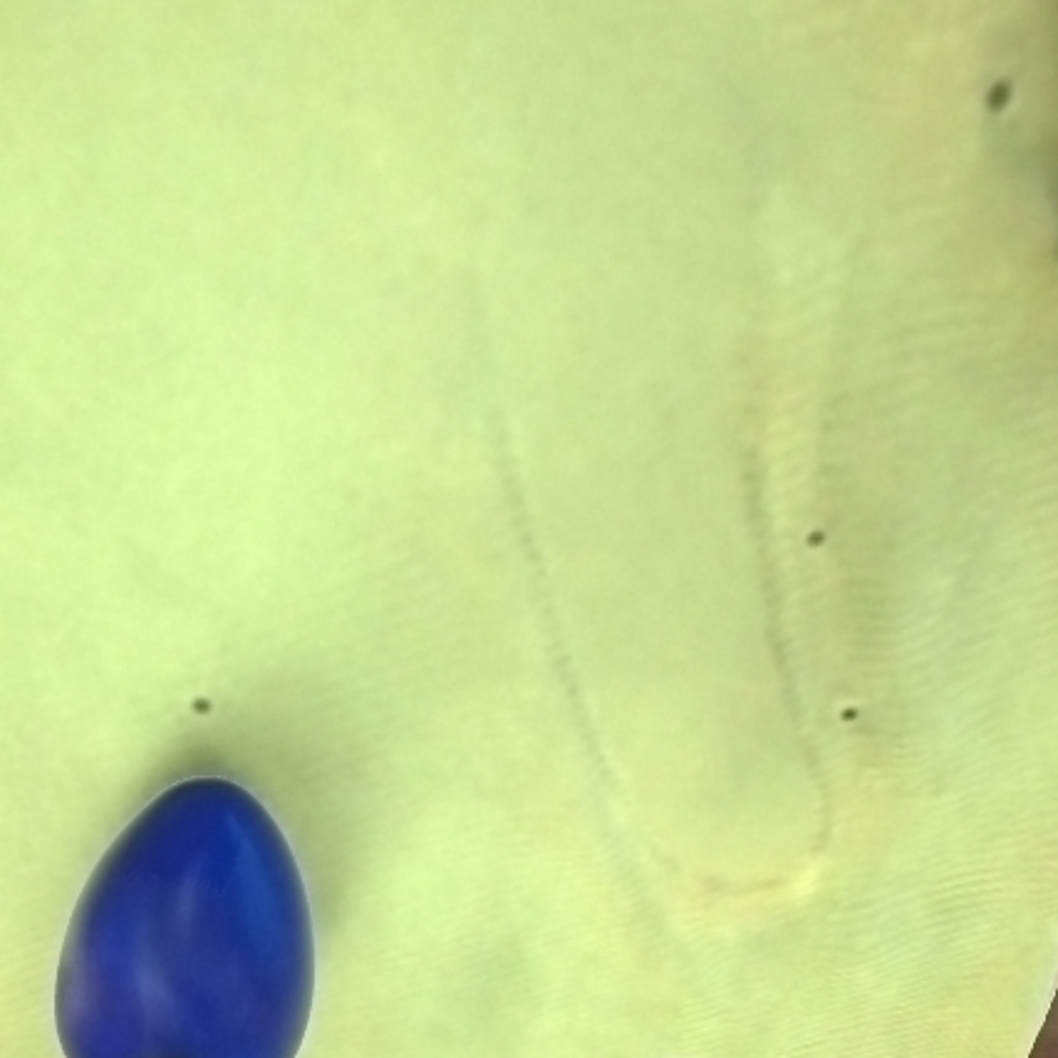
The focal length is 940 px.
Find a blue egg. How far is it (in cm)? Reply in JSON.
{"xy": [177, 962], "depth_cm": 12.0}
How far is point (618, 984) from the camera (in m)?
0.17
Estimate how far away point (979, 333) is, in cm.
11.7
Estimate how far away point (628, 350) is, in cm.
11.9
